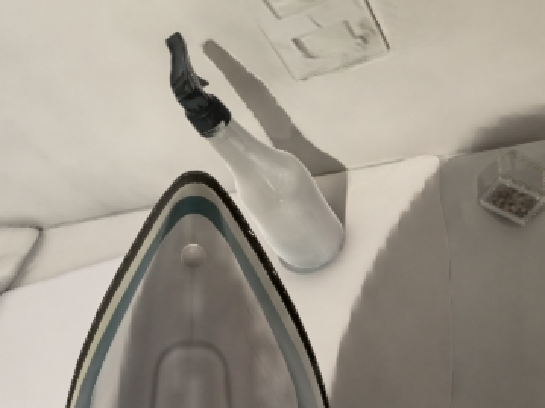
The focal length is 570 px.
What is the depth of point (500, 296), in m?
0.44
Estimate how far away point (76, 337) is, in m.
0.67
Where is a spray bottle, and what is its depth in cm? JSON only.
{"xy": [284, 208], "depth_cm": 48.4}
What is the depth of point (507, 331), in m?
0.42
